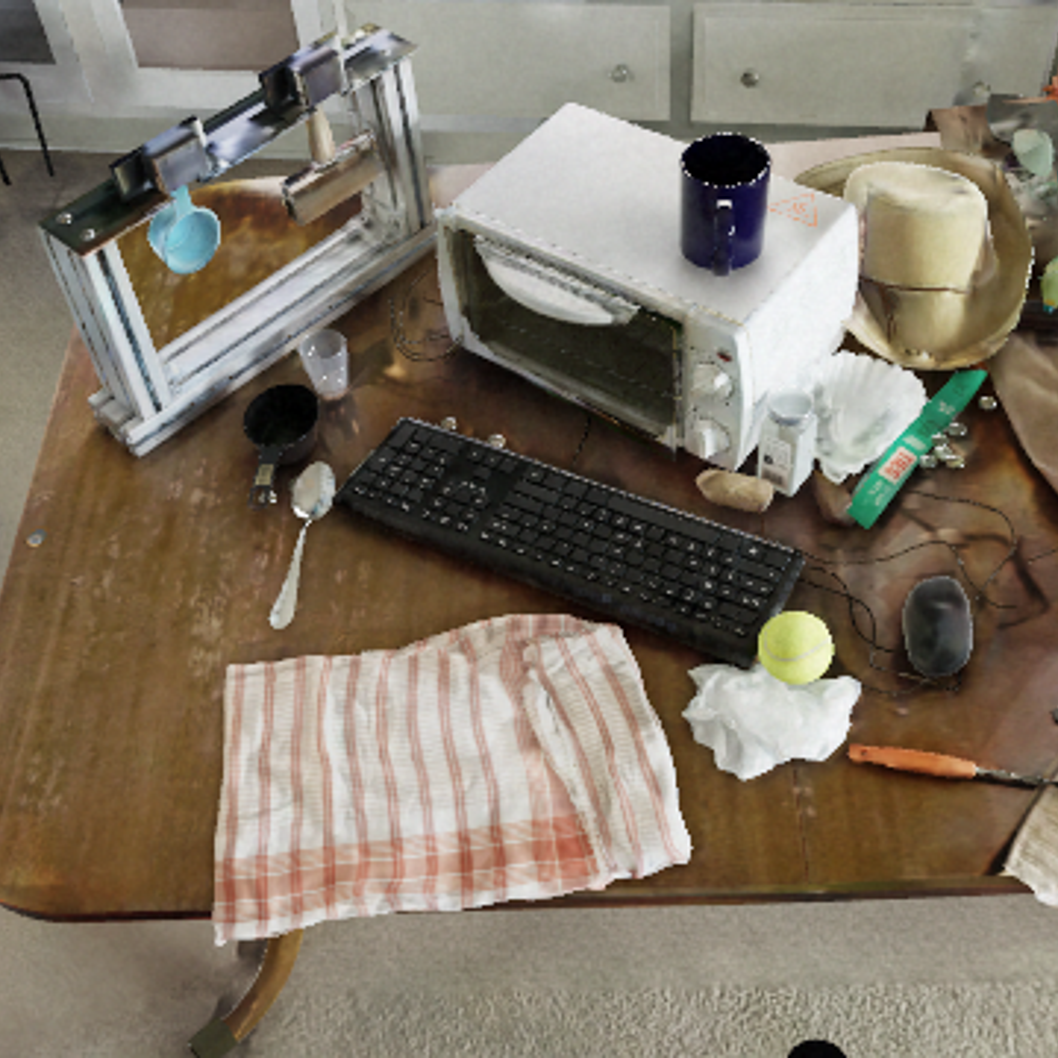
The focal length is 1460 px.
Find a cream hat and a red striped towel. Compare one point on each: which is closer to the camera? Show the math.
Cream hat: at (947, 289), depth ≈ 150.4 cm
Red striped towel: at (333, 745), depth ≈ 130.8 cm
Compare the depths: 130.8 < 150.4
Answer: red striped towel
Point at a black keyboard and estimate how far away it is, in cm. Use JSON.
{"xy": [724, 583], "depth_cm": 136.8}
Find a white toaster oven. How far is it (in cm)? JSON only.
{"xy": [659, 333], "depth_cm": 135.8}
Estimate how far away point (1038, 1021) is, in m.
1.894
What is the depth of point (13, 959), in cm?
207.5
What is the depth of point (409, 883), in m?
1.217
